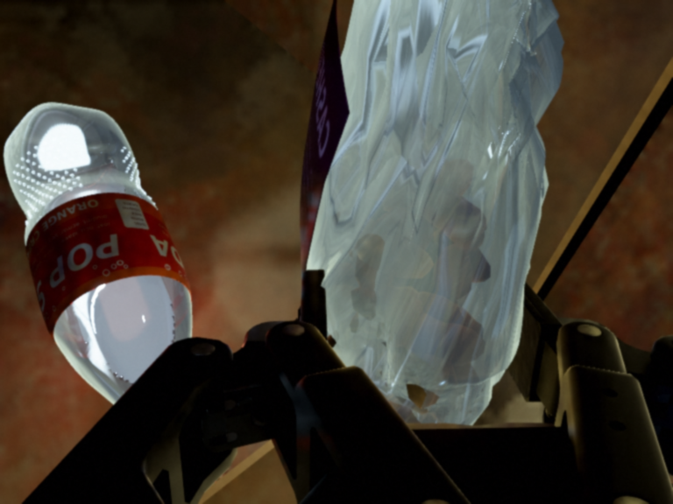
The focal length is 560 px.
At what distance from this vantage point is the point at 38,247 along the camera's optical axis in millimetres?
282

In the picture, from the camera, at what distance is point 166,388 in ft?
0.330

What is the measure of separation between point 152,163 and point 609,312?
1.045 ft

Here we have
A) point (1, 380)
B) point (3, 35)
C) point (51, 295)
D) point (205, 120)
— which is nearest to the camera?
point (51, 295)

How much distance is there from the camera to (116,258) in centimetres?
27.0

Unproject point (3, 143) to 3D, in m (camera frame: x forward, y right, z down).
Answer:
(0.414, -0.247, -0.081)

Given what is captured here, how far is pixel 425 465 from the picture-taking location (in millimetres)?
77

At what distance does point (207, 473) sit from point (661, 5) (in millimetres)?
252

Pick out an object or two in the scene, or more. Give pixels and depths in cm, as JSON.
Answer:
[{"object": "bottle", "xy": [74, 201], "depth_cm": 28.8}]

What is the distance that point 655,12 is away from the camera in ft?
0.782

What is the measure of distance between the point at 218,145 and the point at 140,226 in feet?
0.481

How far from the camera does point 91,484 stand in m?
0.079

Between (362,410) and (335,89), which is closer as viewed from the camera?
(362,410)

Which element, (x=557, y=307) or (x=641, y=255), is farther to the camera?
(x=557, y=307)

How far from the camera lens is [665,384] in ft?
0.378

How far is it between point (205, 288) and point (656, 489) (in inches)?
11.81

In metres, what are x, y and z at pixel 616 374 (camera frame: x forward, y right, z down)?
(0.099, 0.050, 0.022)

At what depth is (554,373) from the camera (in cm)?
12.6
